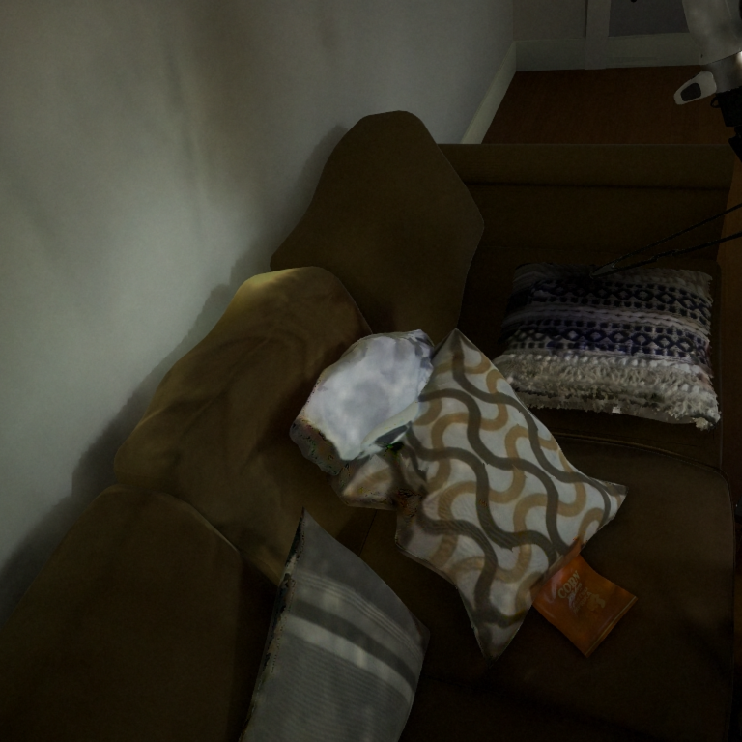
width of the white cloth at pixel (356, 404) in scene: 5.4 in
